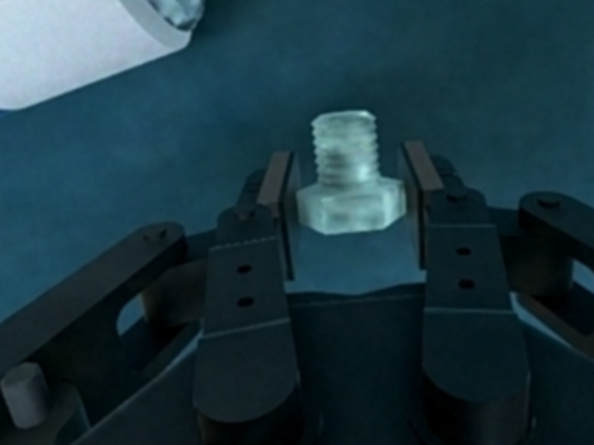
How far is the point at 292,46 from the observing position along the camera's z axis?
0.177 meters

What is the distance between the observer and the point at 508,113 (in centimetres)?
18.5

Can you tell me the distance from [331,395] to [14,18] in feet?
0.349

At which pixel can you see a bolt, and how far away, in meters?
(351,198), 0.136 meters

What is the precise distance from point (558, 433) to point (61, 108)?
0.187m

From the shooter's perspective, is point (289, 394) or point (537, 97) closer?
point (289, 394)

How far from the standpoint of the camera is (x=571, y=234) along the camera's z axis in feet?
0.310

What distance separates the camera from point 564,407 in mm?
64

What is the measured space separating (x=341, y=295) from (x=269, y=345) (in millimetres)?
25

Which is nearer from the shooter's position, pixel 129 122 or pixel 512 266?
pixel 512 266

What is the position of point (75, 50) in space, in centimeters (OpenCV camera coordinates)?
(-5.3, -4.2, 12.8)

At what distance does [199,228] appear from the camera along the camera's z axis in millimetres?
217

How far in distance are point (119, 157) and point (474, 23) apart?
0.139m

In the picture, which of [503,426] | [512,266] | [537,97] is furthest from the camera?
[537,97]

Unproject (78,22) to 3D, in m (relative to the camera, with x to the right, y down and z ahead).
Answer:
(-0.050, -0.046, 0.120)

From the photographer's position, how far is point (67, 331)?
0.301ft

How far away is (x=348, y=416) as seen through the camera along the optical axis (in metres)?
0.069

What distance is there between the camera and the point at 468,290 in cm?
7.7
